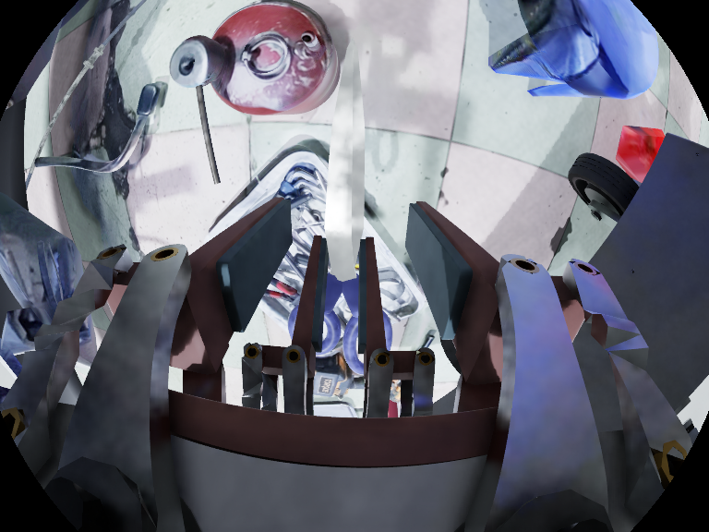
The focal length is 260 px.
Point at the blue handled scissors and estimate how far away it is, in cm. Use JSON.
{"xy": [340, 170], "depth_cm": 12.4}
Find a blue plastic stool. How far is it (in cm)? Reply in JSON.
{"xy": [545, 54], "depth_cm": 14.3}
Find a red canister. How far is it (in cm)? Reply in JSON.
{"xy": [192, 54], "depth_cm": 12.5}
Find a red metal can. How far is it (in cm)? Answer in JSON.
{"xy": [258, 53], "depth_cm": 14.6}
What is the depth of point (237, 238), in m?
0.062
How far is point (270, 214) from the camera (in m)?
0.083
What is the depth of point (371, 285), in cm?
12.8
